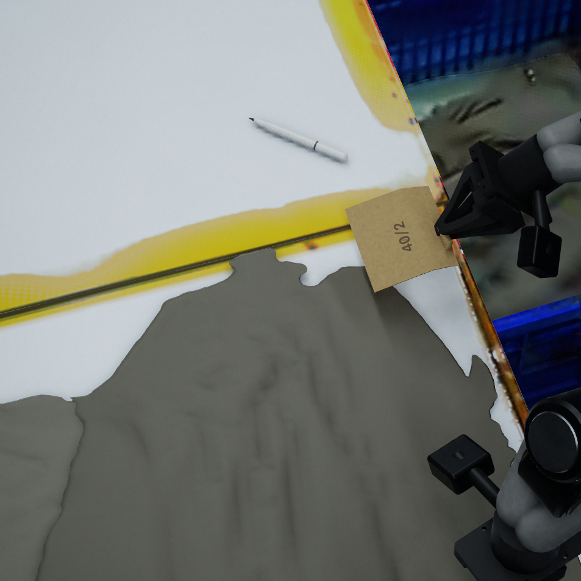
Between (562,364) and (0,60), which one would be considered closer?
(0,60)

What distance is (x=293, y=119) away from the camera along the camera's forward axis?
1717 millimetres

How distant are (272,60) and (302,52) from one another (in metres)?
0.039

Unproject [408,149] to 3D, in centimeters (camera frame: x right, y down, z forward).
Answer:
(13.5, -16.2, 168.4)

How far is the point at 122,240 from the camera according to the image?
1632 millimetres

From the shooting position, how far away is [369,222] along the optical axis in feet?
5.041

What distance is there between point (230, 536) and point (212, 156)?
50.9 centimetres

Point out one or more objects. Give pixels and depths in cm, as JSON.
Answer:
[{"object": "white marker pen", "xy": [286, 133], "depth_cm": 169.2}, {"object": "brown paper slip", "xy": [383, 226], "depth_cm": 153.0}]

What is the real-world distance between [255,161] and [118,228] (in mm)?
177

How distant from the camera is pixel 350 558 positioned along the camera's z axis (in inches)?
53.61

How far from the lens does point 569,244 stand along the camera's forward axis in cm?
227.8

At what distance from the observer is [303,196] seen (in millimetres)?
1654

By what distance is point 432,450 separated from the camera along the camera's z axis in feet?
4.774

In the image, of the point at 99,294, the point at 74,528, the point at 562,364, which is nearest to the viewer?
the point at 74,528

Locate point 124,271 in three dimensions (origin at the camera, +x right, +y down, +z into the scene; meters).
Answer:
(-0.183, -0.021, 1.609)

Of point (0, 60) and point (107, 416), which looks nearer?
point (107, 416)

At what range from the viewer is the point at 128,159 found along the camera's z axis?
1.695 meters

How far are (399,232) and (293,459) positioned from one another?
269 mm
